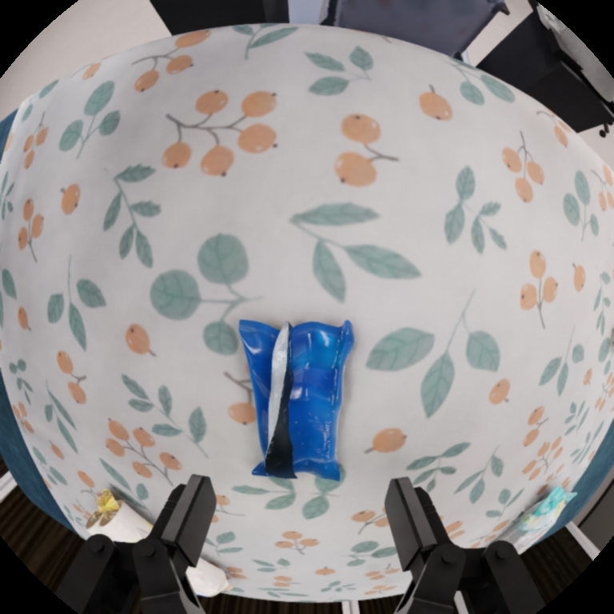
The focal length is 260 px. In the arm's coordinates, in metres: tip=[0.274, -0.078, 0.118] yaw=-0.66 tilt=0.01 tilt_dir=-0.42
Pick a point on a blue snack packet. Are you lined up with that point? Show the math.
Blue snack packet: pixel (286, 428)
Going straight down, the gripper lands at: (300, 428)
Offset right in the image ≈ -0.007 m
Offset up in the image ≈ 0.004 m
Image right, in the arm's axes = (cos(yaw), sin(yaw)) = (cos(-0.66), sin(-0.66)) = (0.790, -0.613)
Image up, in the arm's axes = (-sin(yaw), cos(yaw)) = (0.613, 0.790)
Move = offset right * image right + offset up * image up = -0.007 * (0.790, -0.613) + 0.004 * (0.613, 0.790) = (-0.003, 0.007) m
Goal = tip + move = (0.274, -0.078) + (-0.003, 0.007) = (0.271, -0.071) m
Length of the move = sqrt((-0.003)^2 + 0.007^2) = 0.008 m
Lined up (within 0.02 m)? 0.008 < 0.02, so yes
